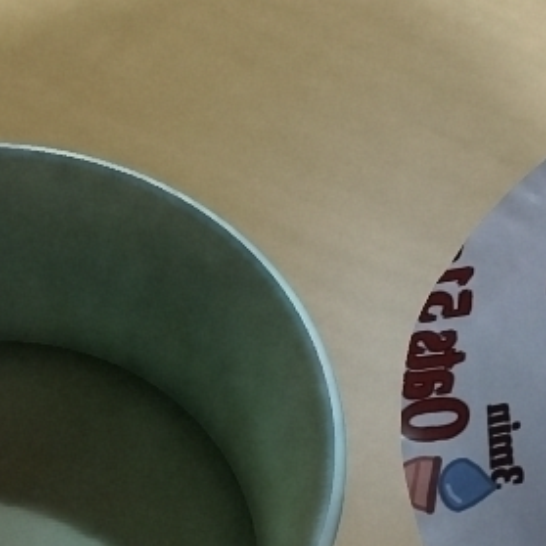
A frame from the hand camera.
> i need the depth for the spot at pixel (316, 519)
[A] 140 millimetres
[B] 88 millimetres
[A] 140 millimetres
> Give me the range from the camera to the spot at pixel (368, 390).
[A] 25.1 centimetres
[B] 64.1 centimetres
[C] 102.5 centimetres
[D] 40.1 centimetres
[A] 25.1 centimetres
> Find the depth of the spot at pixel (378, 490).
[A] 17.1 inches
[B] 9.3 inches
[B] 9.3 inches
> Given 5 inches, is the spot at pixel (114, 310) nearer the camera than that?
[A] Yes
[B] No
[B] No
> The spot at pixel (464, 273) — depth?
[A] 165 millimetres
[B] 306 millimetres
[A] 165 millimetres
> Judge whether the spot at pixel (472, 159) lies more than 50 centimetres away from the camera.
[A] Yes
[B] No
[B] No
